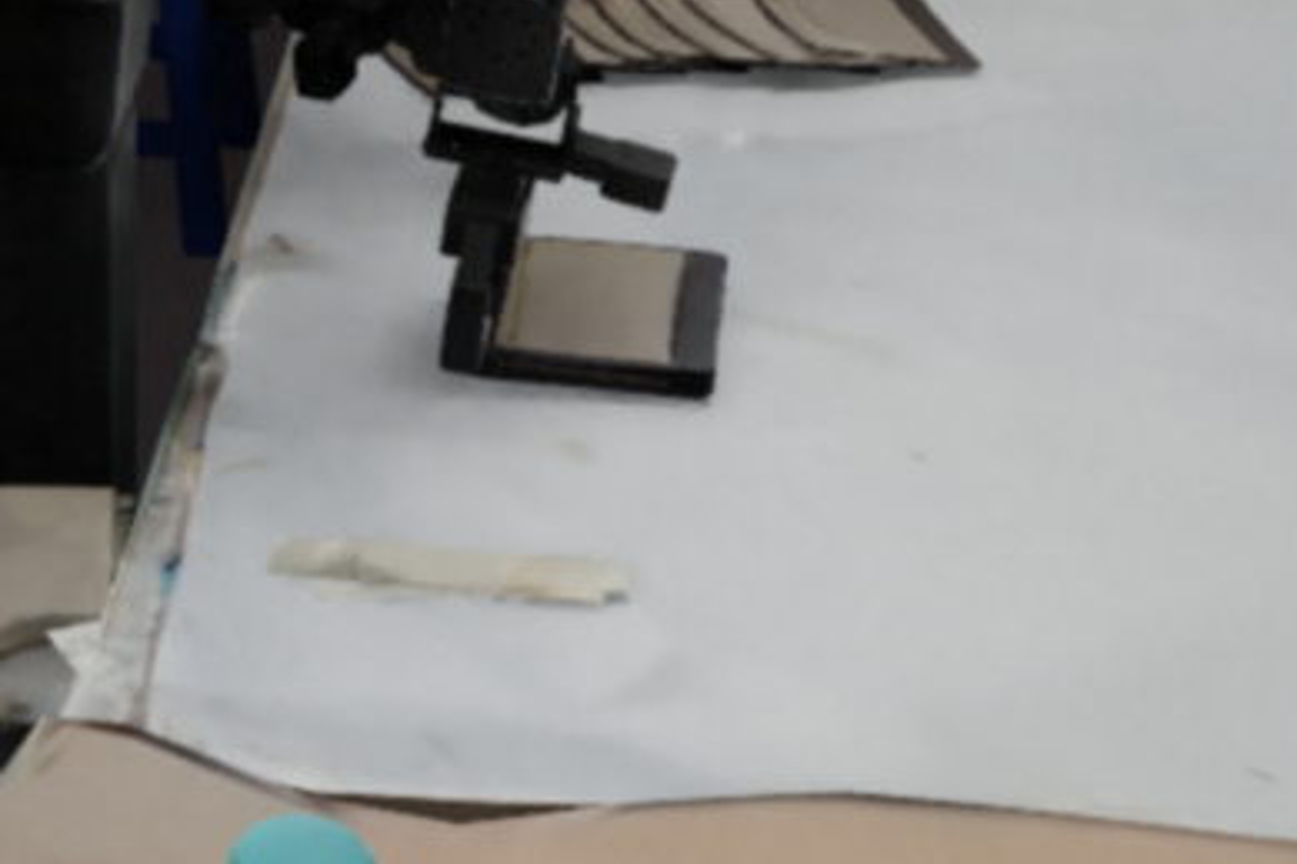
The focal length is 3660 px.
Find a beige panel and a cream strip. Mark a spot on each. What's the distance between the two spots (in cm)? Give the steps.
Beige panel: pixel (585, 291), depth ≈ 266.4 cm
Cream strip: pixel (515, 575), depth ≈ 232.9 cm
Difference across the image ≈ 17.6 cm
Depth difference = 266.4 − 232.9 = 33.5 cm
Straight-line distance = √(difference across the image² + depth difference²) = √(17.6² + 33.5²) = 37.8 cm
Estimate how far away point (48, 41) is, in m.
2.61
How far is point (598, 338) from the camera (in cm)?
260.2
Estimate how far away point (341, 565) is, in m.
2.33
